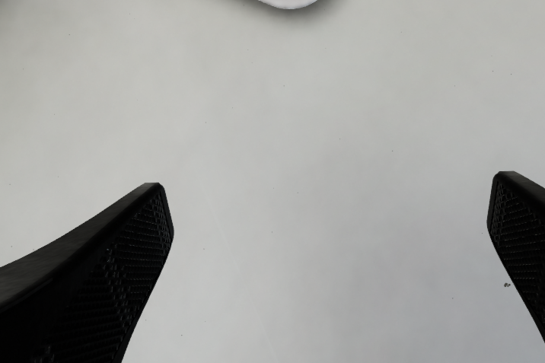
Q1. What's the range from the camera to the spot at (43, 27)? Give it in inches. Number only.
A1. 11.3

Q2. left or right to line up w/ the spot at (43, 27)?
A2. left

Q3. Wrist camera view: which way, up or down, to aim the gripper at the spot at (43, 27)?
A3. up

